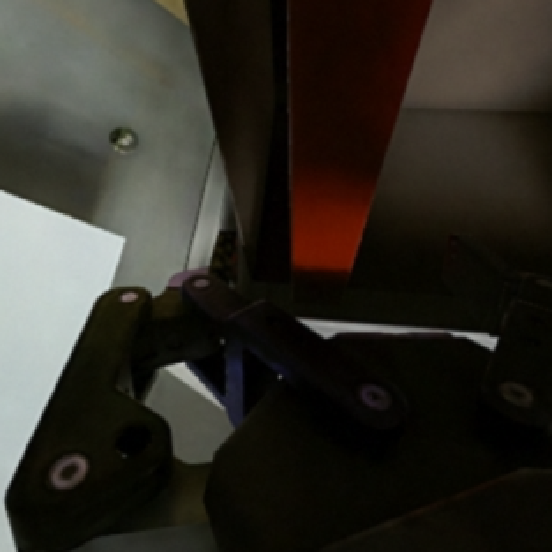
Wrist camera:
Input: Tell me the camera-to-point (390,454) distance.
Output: Around 7.3 cm
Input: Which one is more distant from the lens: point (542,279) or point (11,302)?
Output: Point (11,302)
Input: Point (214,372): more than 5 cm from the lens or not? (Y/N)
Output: Y
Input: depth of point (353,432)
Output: Around 7.4 cm
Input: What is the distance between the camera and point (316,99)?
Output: Around 12.8 cm
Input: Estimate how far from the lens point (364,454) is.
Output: Around 7.3 cm
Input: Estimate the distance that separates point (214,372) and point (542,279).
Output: Around 9.9 cm
